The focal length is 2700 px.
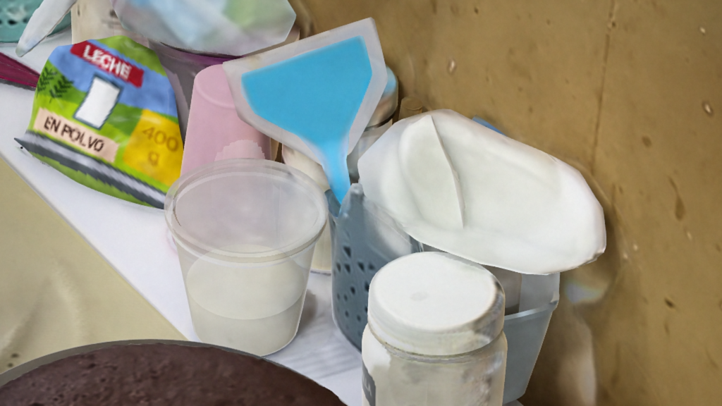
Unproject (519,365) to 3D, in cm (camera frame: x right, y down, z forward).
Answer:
(11.1, 11.4, 189.9)

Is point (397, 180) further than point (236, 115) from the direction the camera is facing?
No

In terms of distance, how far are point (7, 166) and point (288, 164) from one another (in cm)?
25.4

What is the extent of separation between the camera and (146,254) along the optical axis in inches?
80.64

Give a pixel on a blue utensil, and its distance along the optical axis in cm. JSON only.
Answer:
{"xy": [278, 94], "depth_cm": 195.6}

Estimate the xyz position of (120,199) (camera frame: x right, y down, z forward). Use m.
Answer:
(-0.187, -0.002, 2.102)

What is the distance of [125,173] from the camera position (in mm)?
2087

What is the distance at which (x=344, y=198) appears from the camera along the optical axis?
1.890m

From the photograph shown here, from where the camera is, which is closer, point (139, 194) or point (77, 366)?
point (77, 366)

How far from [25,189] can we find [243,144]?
0.686 ft

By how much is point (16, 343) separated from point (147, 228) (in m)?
0.171

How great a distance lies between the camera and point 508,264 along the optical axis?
1.804m

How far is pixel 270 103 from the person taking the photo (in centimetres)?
195.8

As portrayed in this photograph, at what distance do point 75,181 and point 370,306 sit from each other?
0.411m

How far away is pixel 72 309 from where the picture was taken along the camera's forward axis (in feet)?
6.522

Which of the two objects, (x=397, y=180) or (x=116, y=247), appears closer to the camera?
(x=397, y=180)

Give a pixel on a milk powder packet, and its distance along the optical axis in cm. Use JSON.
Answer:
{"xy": [114, 108], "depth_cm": 209.6}

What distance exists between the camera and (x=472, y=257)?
1.808 metres

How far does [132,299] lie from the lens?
200.1cm
